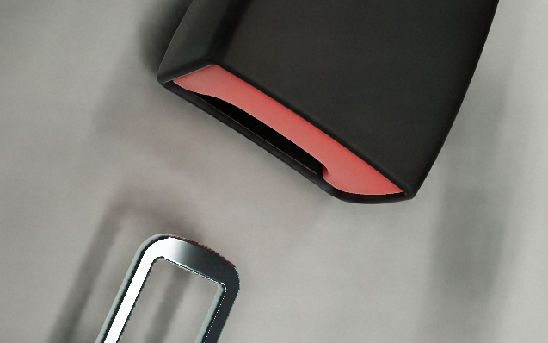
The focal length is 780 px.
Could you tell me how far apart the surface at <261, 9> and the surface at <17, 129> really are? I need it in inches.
Roughly 2.0 in.

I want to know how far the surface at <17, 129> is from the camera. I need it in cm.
Roughly 14.4 cm.

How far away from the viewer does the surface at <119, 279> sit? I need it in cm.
Roughly 15.3 cm.

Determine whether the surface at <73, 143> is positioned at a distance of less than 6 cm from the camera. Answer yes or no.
No.

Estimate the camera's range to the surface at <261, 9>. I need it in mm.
Roughly 130 mm.

